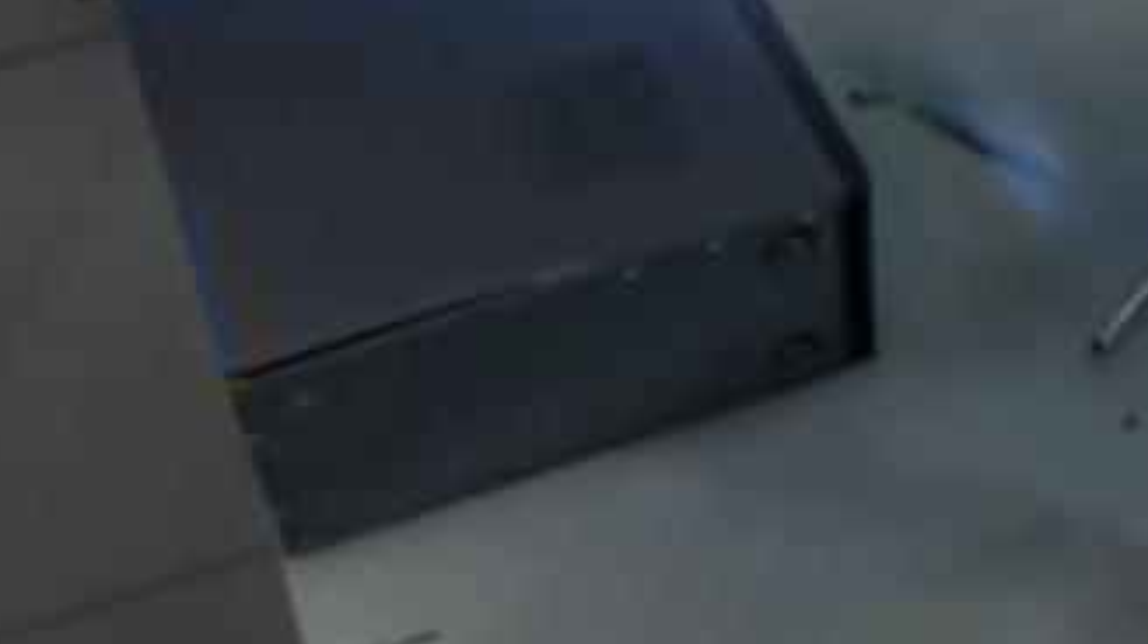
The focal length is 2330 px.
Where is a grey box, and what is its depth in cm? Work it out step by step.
Position in the image: (463, 197)
Edges: (196, 273), (807, 69)
Size in the image = √((807 − 196)² + (273 − 69)²) = 644 px
Real size ≈ 36.8 cm
Depth = focal length × real size / size in the image = 2330 × 36.8 / 644 = 133.1 cm
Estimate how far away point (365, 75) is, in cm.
139.2
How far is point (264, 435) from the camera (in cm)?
126.5
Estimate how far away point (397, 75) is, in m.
1.390
